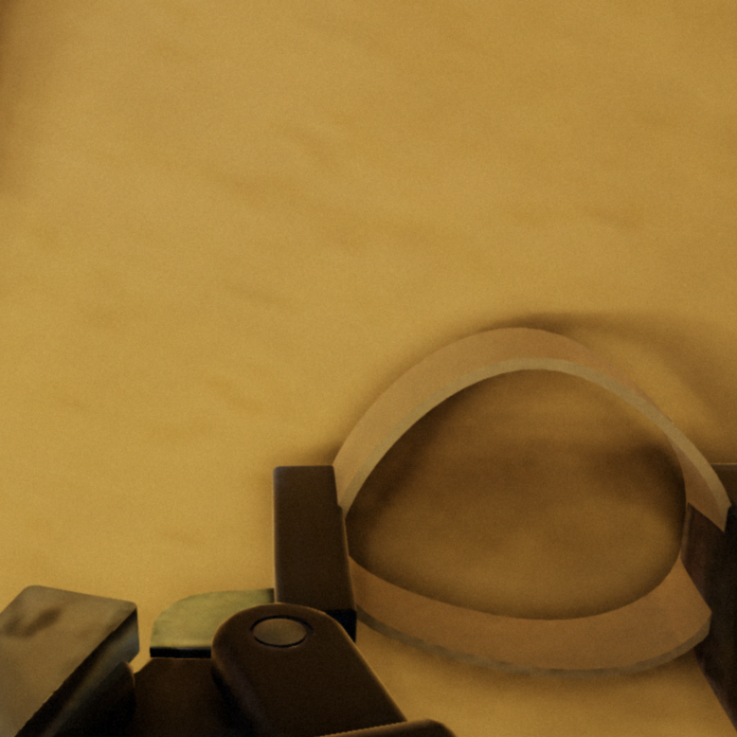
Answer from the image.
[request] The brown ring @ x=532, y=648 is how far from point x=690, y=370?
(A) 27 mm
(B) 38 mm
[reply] B
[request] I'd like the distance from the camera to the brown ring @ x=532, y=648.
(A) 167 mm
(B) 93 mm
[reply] A
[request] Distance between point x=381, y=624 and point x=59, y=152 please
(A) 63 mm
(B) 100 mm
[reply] A
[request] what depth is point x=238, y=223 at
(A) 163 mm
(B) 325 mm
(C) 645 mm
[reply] A
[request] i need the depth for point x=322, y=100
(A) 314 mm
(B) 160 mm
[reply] B
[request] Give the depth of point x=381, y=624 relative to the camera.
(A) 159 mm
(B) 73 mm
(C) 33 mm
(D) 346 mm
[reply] A
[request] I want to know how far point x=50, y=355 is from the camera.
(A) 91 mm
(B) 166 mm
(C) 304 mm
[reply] B
